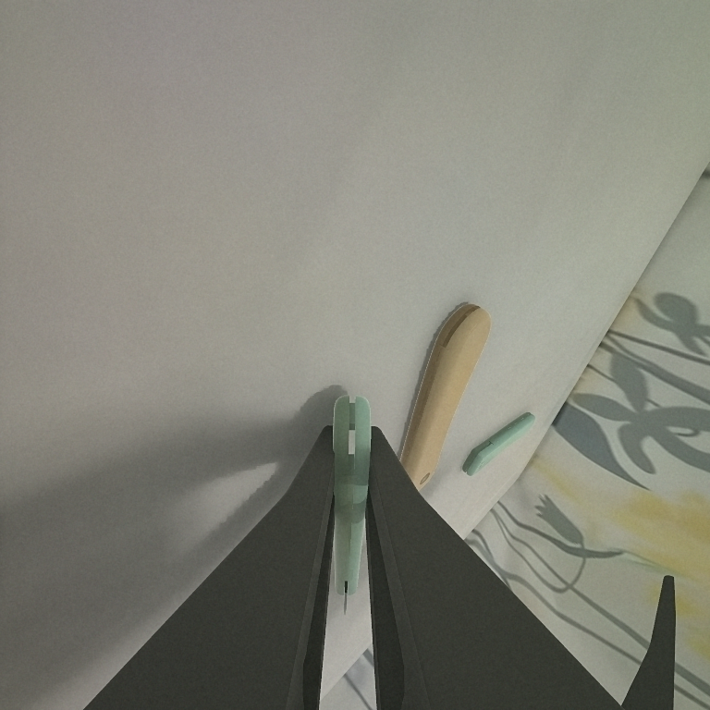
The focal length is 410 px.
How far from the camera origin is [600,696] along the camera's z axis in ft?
0.133

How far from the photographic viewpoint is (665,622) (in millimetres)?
169

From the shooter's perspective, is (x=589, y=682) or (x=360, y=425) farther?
(x=360, y=425)

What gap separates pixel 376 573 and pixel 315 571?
35 mm

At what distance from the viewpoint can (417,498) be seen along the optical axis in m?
0.074

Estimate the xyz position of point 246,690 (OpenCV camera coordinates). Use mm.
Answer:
(-11, 33, 40)

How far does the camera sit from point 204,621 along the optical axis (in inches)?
1.88

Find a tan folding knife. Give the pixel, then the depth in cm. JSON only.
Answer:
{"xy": [447, 361], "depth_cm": 12.6}

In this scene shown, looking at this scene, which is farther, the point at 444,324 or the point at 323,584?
the point at 444,324

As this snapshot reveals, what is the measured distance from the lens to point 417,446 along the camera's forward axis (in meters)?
0.154

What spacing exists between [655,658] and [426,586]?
0.580ft

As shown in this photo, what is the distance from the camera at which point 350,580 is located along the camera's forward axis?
142mm

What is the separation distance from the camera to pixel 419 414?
0.145m

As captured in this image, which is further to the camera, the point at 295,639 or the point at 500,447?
the point at 500,447

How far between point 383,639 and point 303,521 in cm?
3.8

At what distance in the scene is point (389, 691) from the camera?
79 millimetres

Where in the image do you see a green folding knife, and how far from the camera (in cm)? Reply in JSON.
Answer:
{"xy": [352, 479], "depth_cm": 9.4}

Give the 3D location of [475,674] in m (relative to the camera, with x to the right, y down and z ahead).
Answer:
(0.012, 0.033, 0.042)
